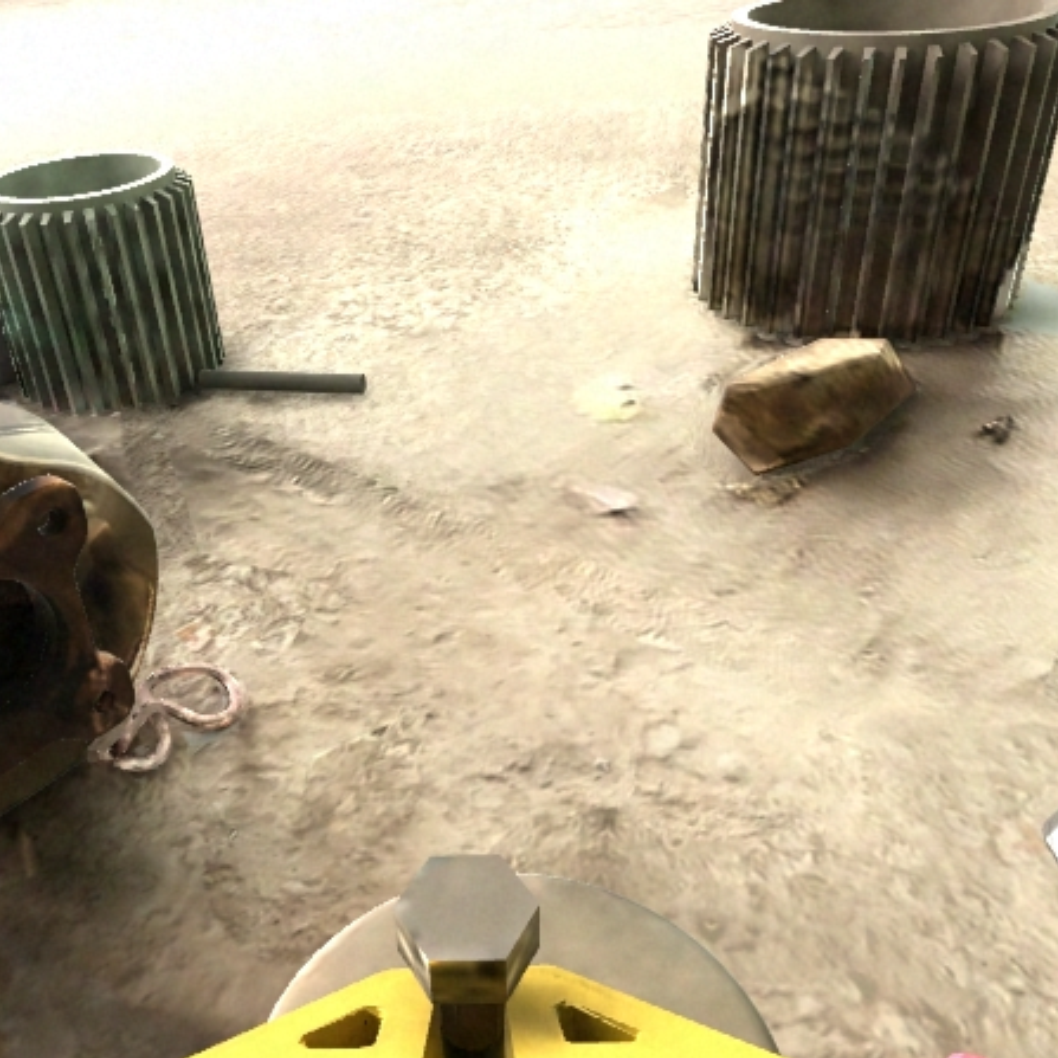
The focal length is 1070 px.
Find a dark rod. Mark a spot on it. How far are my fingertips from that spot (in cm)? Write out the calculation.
Where the fingertips would meet: pixel (474, 1016), depth ≈ 9.2 cm
Dark rod: pixel (337, 382), depth ≈ 112.8 cm
Ahead = object depth - fingertip depth = 112.8 - 9.2 = 103.6 cm
Right of the fingertips ≈ -9.3 cm
Down from the fingertips ≈ -23.4 cm
Straight-line distance = sqrt(ahead^2 + right^2 + down^2) = sqrt(103.6^2 + (-9.3)^2 + (-23.4)^2) = 106.6 cm
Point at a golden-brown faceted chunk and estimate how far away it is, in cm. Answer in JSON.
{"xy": [775, 427], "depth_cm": 94.8}
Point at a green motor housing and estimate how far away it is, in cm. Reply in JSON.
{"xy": [131, 292], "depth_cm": 108.0}
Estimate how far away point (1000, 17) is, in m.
1.16
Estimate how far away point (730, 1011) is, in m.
0.21
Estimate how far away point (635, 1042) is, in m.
0.07
